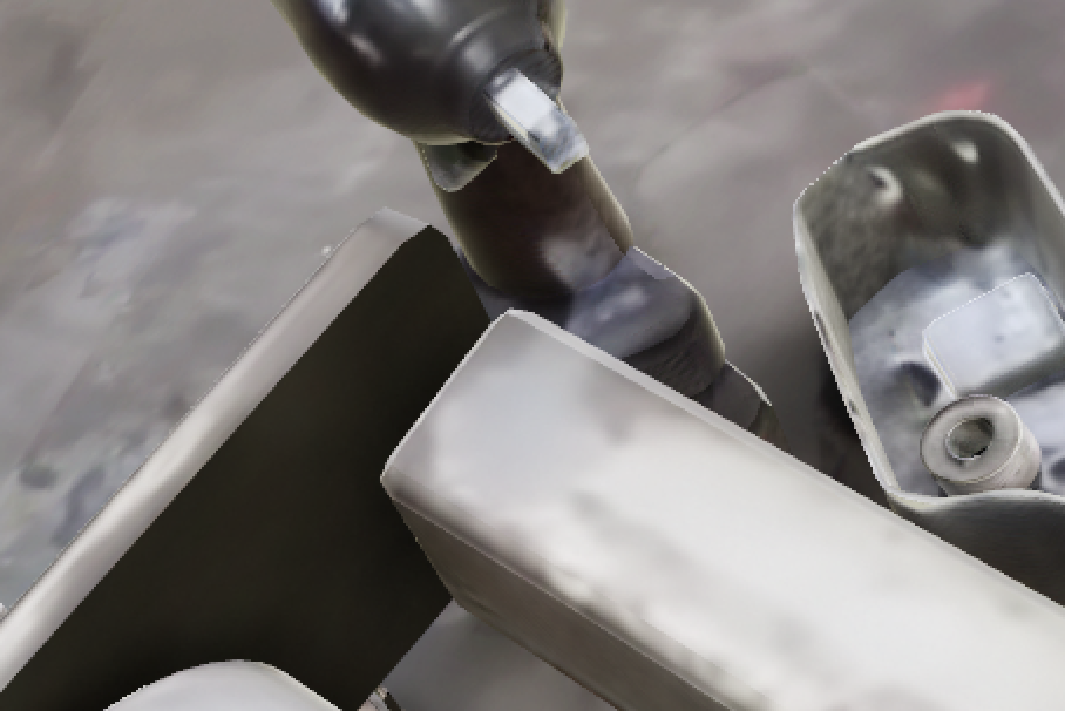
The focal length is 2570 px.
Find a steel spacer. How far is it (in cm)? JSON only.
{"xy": [951, 456], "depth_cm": 80.4}
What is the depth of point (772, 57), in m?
0.99
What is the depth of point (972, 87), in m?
0.95
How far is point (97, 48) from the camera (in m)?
1.13
